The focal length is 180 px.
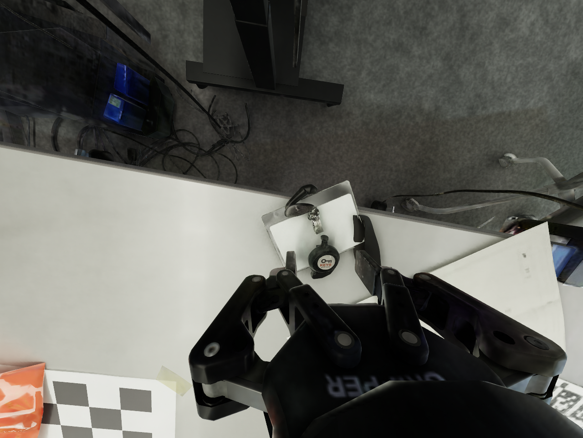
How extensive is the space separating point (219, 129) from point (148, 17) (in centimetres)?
49.5

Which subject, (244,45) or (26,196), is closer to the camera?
(26,196)

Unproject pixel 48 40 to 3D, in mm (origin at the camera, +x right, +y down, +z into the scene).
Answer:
(-778, -569, 567)

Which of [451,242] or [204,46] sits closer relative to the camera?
[451,242]

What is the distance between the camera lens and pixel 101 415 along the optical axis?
241 millimetres

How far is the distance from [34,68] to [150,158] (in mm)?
376

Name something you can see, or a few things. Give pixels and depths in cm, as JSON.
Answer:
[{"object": "chair", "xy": [570, 185], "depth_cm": 54.6}, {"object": "black cord reel", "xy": [324, 261], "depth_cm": 16.5}, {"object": "black strap", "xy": [373, 247], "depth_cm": 18.1}]

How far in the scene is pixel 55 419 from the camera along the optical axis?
240 millimetres

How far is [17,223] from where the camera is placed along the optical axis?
0.583 feet

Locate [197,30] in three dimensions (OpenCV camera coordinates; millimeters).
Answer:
(-396, -791, 747)

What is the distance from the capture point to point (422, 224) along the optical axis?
18.7cm

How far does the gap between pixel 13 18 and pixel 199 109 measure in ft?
1.74

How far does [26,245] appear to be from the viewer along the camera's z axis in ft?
0.60

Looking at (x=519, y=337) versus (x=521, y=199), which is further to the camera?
(x=521, y=199)

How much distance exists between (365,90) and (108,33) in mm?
959

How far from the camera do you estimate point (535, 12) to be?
757 mm

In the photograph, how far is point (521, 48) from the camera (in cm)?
78.7

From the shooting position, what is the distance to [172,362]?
223 mm
